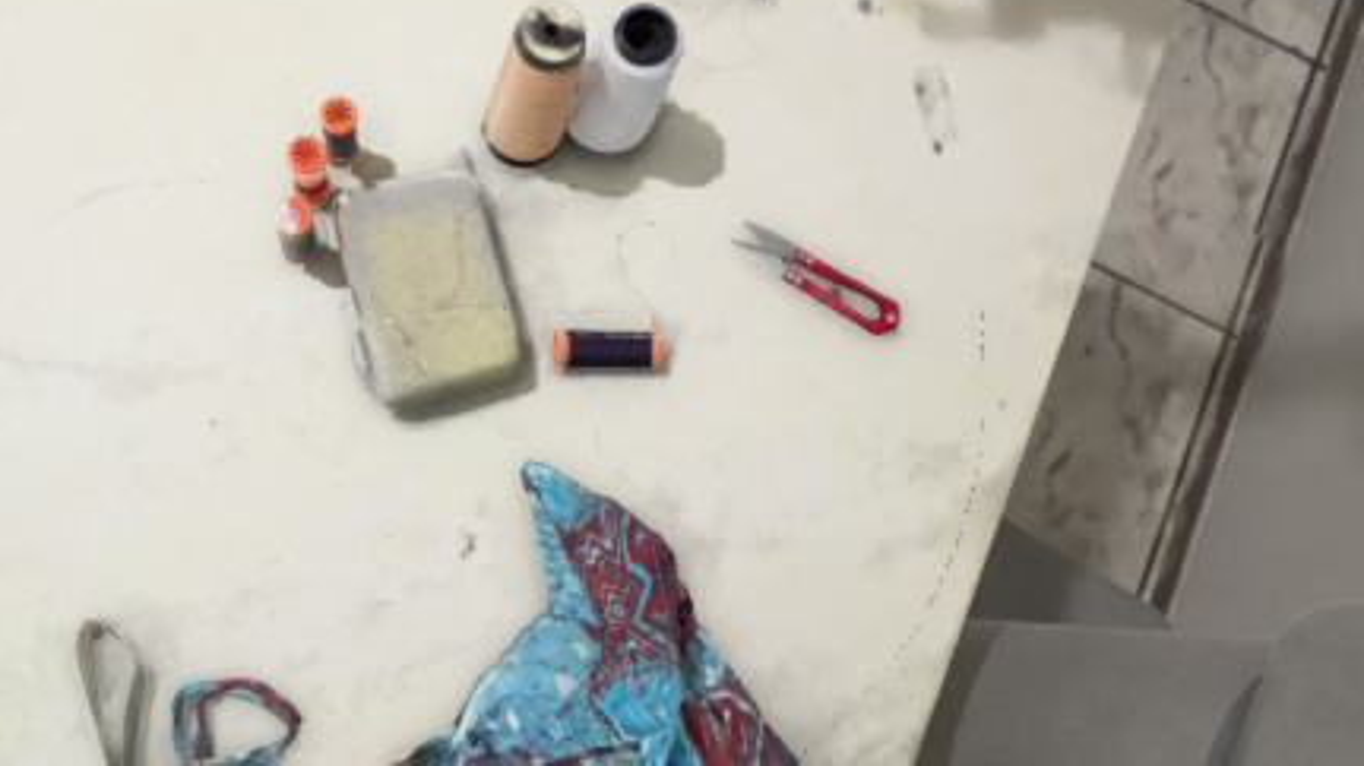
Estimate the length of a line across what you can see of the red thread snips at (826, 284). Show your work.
Real span ≈ 8.8 cm
Endpoints: (760, 246), (898, 325)
Span in pixels = √((898 - 760)² + (325 - 246)²) = 159 px
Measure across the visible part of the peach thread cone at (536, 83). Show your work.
Real span ≈ 3.8 cm
Endpoints: (500, 71), (572, 95)
Span in pixels = √((572 - 500)² + (95 - 71)²) = 76 px
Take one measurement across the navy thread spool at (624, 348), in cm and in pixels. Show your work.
Real span ≈ 5.9 cm
Endpoints: (553, 348), (664, 348)
Span in pixels = 664 - 553 = 111 px
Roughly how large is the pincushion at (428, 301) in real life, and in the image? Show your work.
Real span ≈ 11.7 cm
Endpoints: (398, 177), (452, 395)
Span in pixels = √((452 - 398)² + (395 - 177)²) = 225 px
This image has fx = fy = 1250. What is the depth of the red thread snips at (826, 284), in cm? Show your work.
Depth = focal length × real span / span in pixels = 1250 × 8.8 / 159 = 69.2 cm
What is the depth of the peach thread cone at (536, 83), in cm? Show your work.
Depth = focal length × real span / span in pixels = 1250 × 3.8 / 76 = 62.5 cm
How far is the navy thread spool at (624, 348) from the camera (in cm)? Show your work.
Depth = focal length × real span / span in pixels = 1250 × 5.9 / 111 = 66.4 cm
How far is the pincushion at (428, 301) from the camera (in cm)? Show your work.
Depth = focal length × real span / span in pixels = 1250 × 11.7 / 225 = 65.0 cm
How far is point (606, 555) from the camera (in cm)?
63.8
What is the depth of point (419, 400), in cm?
64.3
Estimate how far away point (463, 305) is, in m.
0.643
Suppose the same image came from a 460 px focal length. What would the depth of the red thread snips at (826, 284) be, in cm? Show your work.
Depth = focal length × real span / span in pixels = 460 × 8.8 / 159 = 25.5 cm
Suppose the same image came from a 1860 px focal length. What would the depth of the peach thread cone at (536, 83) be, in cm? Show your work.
Depth = focal length × real span / span in pixels = 1860 × 3.8 / 76 = 93.0 cm
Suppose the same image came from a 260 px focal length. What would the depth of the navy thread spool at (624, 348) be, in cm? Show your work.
Depth = focal length × real span / span in pixels = 260 × 5.9 / 111 = 13.8 cm
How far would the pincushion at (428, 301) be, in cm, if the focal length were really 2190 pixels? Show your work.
Depth = focal length × real span / span in pixels = 2190 × 11.7 / 225 = 113.9 cm
